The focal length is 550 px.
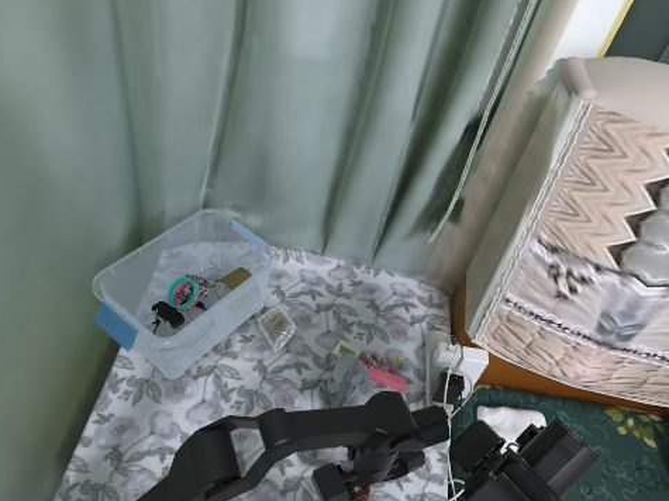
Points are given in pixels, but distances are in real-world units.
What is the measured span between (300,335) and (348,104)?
0.49m

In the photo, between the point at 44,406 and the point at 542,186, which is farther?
the point at 44,406

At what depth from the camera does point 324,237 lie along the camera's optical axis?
4.273 feet

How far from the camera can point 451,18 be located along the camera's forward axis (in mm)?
866

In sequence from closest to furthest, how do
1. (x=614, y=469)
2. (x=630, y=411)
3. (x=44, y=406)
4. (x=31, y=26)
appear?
1. (x=31, y=26)
2. (x=44, y=406)
3. (x=614, y=469)
4. (x=630, y=411)

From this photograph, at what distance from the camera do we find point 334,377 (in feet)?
3.47

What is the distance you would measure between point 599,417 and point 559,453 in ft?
2.61

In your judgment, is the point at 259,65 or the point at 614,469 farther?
the point at 614,469

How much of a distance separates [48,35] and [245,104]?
324mm

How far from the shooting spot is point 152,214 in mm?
1199

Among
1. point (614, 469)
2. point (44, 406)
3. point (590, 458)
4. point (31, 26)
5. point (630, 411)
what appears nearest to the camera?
point (590, 458)

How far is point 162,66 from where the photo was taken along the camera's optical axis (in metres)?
0.92

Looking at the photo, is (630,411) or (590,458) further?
(630,411)

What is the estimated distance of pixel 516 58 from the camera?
900 mm

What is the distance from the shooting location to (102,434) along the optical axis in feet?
3.20

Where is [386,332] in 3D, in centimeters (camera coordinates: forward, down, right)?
(121.4, 18.3, 11.6)

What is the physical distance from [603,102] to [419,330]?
626mm

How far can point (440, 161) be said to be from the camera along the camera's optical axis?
3.361 feet

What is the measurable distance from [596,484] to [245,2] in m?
1.15

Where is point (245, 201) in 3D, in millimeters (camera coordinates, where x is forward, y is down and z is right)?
(1204, -106, -194)

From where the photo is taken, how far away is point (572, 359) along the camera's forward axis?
105.0 centimetres

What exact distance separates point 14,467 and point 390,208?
33.58 inches

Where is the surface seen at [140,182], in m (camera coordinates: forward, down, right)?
(1.242, -0.154, -0.437)
